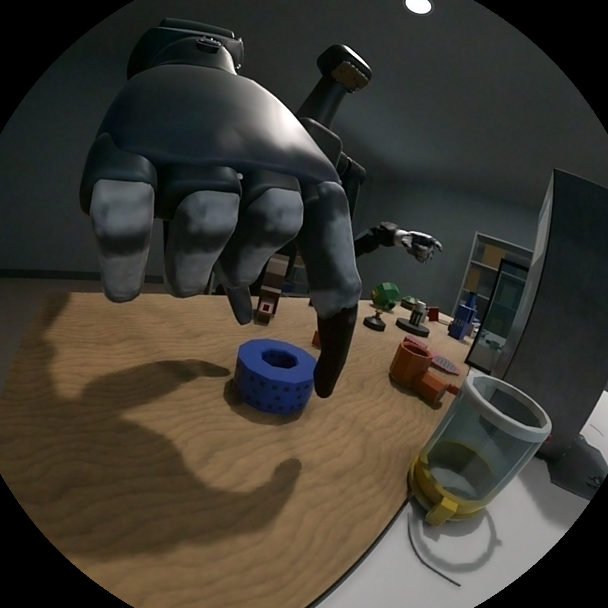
Find the distance between point (x=181, y=373) and the camera.
127 millimetres
how far away is the brown stepped block at (x=276, y=262) from the camera in this shot
270 millimetres
Please report how much more distance separates the camera from the air pump at (x=460, y=328) than from the blue perforated ring at (x=268, y=385).
303 millimetres
